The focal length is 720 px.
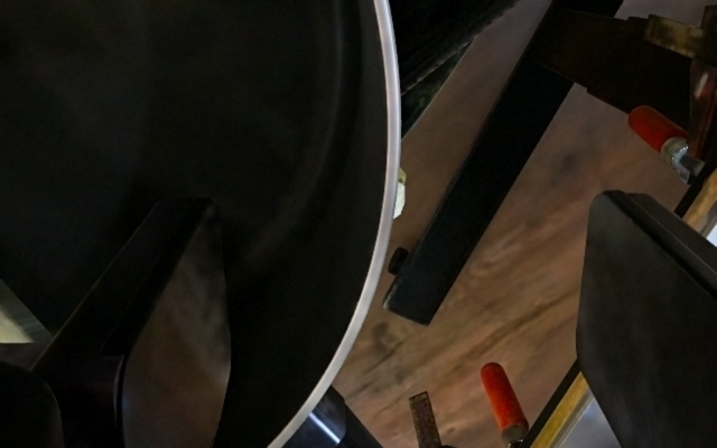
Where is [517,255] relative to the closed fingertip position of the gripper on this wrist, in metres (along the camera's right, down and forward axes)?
(0.265, 0.049, 1.141)

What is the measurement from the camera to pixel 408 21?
0.20 m

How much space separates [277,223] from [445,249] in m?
0.93

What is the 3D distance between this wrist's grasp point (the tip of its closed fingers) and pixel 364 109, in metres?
0.10

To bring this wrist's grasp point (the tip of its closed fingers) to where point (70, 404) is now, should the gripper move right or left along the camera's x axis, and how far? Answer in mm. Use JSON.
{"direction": "left", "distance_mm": 24}

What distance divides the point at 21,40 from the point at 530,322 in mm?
1167

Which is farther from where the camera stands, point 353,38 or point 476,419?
point 476,419

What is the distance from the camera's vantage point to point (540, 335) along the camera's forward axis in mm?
1281

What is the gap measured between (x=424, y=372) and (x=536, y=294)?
0.25m

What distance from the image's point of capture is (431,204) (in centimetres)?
119.0

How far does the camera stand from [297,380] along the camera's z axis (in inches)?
6.00

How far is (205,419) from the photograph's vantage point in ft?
0.22

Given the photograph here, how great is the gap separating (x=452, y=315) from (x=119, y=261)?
4.029 feet

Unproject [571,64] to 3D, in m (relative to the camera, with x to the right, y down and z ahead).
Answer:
(0.258, -0.193, 0.864)

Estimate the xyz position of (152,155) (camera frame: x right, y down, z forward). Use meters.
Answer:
(-0.061, -0.020, 0.211)

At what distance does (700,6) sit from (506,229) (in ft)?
1.47

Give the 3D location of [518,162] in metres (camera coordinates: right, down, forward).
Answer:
(0.242, -0.093, 1.085)

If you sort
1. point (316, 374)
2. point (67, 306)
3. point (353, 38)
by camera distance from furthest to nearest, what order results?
1. point (67, 306)
2. point (353, 38)
3. point (316, 374)

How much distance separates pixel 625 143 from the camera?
1157 millimetres

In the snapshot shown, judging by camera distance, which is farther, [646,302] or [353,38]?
[353,38]

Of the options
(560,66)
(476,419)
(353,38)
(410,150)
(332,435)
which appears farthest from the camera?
(476,419)

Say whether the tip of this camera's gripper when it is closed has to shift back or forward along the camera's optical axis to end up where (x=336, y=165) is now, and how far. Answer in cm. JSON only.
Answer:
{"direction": "forward", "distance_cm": 12.4}

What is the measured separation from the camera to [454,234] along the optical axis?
112.4 cm

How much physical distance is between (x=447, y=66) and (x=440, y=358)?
107.3cm

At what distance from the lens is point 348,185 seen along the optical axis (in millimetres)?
185

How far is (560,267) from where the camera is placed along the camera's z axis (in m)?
1.23

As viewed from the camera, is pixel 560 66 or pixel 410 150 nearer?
pixel 560 66
